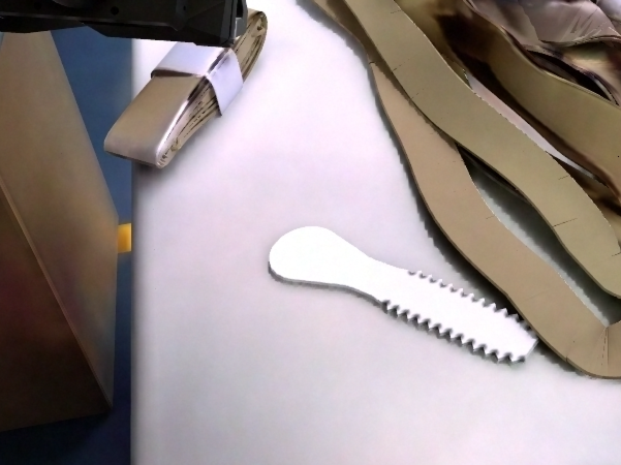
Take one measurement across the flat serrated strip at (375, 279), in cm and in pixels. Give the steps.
Physical size: about 17.6 cm
Endpoints: (275, 242), (536, 340)
Size in the image = sqrt((536 - 275)^2 + (340 - 242)^2) = 279 px
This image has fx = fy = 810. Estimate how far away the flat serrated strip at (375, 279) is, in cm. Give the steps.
Depth = focal length * physical size / size in the image = 810 * 17.6 / 279 = 51.1 cm
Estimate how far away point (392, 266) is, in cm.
49.4
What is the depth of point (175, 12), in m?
0.386
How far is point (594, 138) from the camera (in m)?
0.528
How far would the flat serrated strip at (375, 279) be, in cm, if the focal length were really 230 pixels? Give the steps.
Depth = focal length * physical size / size in the image = 230 * 17.6 / 279 = 14.5 cm
